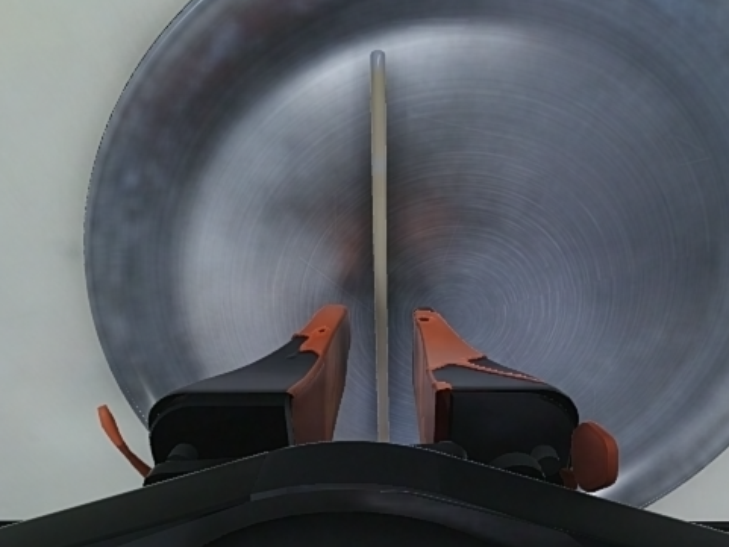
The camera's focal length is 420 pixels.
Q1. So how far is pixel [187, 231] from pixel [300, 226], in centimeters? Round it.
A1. ~4 cm

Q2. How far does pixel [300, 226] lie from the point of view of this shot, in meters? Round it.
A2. That's 0.15 m.

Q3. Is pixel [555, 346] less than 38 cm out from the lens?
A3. Yes.

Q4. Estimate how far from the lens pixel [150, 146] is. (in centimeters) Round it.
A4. Somewhere near 14 cm.

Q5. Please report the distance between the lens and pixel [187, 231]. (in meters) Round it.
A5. Its depth is about 0.16 m.

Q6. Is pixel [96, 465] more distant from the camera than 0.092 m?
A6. Yes.

